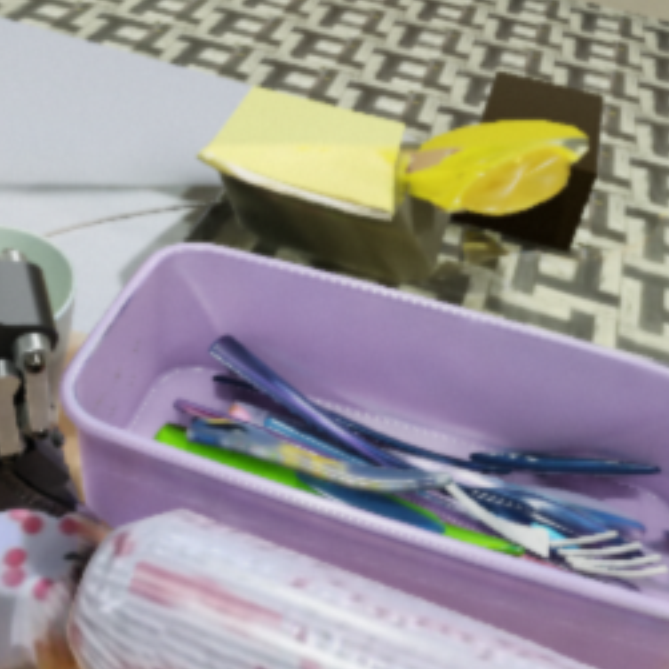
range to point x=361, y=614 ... 32.4 cm
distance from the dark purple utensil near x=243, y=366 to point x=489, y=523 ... 13.5 cm
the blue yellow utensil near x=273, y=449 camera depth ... 43.4 cm
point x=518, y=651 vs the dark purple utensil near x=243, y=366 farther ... the dark purple utensil near x=243, y=366
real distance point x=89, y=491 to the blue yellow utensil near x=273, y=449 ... 8.6 cm
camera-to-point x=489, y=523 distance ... 43.2 cm
